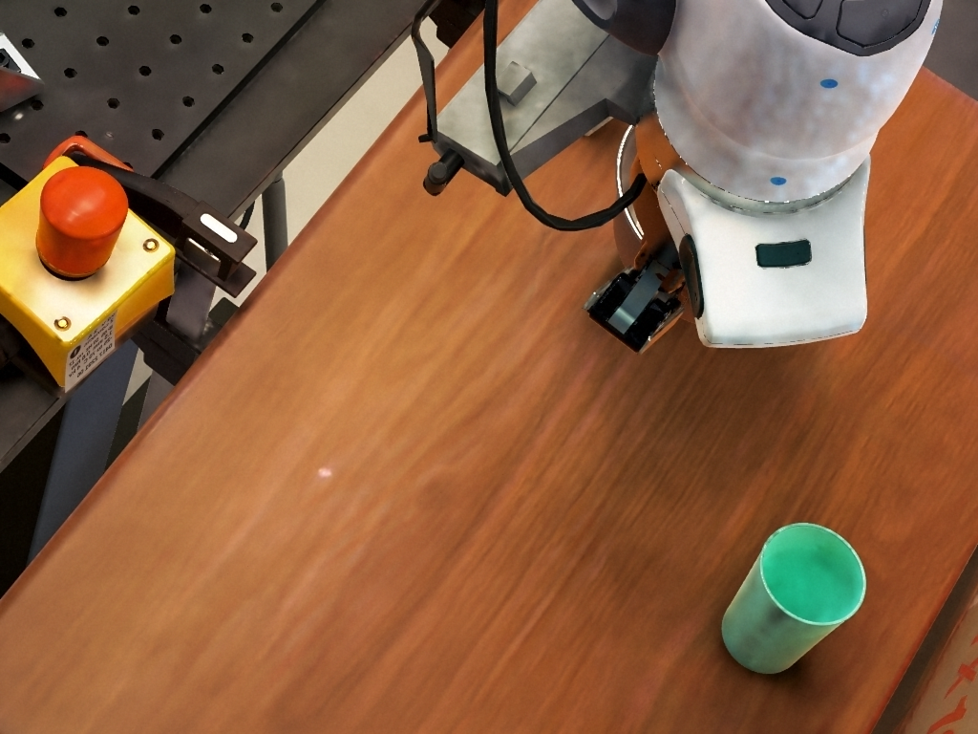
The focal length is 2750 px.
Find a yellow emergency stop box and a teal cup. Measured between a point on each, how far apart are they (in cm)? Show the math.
Yellow emergency stop box: at (92, 248), depth ≈ 116.1 cm
Teal cup: at (797, 583), depth ≈ 124.0 cm
Gap across the image ≈ 34.1 cm
Depth gap = 124.0 − 116.1 = 7.9 cm
Distance = √(gap across the image² + depth gap²) = √(34.1² + 7.9²) = 35.0 cm
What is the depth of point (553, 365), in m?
1.293
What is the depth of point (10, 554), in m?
1.814
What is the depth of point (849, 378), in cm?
133.5
